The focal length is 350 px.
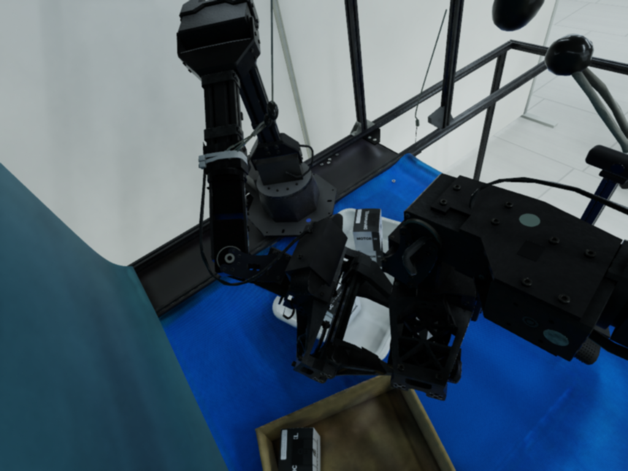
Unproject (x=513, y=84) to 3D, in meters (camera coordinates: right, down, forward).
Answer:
(0.574, -0.434, 1.008)

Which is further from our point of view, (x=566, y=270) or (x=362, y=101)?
(x=362, y=101)

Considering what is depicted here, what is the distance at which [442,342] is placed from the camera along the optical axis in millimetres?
293

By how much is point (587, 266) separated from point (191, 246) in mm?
800

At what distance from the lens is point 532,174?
1789 mm

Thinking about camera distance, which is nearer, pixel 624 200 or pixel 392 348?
pixel 392 348

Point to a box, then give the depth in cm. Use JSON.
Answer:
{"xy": [370, 220], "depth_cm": 63.7}

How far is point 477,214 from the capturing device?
0.676ft

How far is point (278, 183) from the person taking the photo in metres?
0.754

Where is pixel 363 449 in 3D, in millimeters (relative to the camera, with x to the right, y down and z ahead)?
(71, 308, 502)

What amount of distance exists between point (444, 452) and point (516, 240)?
355mm

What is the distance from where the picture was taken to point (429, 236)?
22.0 cm

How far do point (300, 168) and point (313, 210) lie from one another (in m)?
0.100

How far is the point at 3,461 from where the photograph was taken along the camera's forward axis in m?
0.235

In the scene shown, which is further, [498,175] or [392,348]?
[498,175]

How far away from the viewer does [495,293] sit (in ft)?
0.590

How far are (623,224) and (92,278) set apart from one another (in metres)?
1.938

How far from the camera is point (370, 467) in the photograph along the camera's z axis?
486 mm
